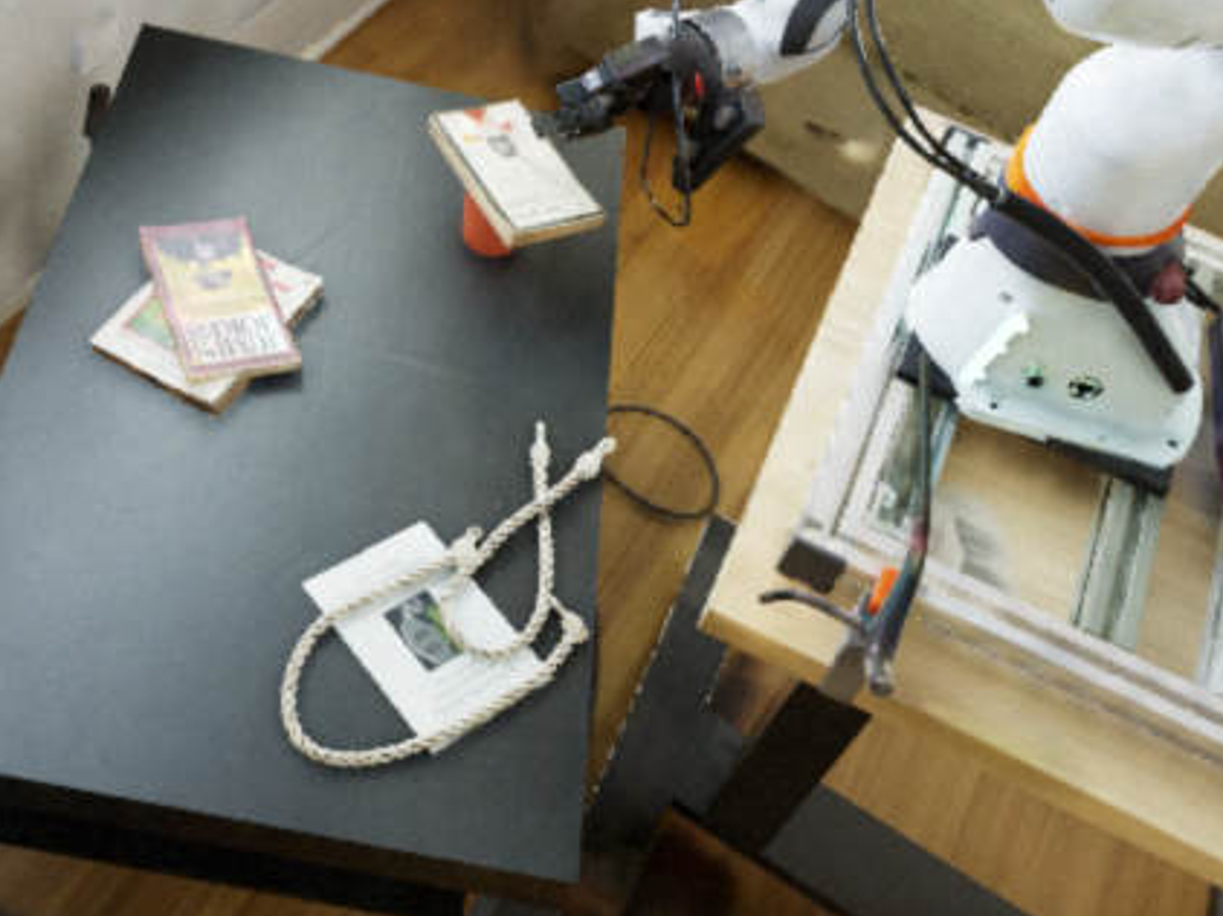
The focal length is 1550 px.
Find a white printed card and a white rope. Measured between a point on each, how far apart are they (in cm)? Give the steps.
White printed card: pixel (418, 665), depth ≈ 126.1 cm
White rope: pixel (407, 578), depth ≈ 129.7 cm
Gap across the image ≈ 6.8 cm
Depth gap = 129.7 − 126.1 = 3.6 cm
Total distance = √(gap across the image² + depth gap²) = √(6.8² + 3.6²) = 7.7 cm
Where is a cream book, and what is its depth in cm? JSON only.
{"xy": [531, 201], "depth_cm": 148.8}
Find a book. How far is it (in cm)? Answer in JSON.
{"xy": [126, 346], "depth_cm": 140.3}
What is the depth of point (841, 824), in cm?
167.2
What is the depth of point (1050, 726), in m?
1.01
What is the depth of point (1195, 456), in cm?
117.8
